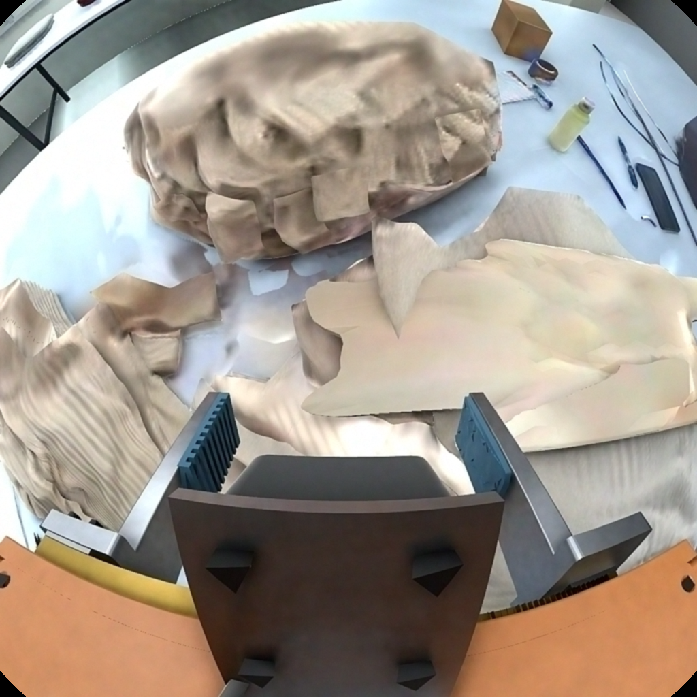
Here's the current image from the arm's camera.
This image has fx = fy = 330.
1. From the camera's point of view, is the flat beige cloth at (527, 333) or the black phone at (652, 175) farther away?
black phone
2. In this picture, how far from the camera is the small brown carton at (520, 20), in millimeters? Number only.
374
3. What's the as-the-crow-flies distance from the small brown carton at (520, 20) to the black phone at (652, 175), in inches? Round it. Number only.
18
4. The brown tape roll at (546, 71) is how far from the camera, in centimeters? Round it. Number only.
43
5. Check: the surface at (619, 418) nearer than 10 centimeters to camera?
Nope.
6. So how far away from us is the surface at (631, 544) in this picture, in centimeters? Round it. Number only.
5
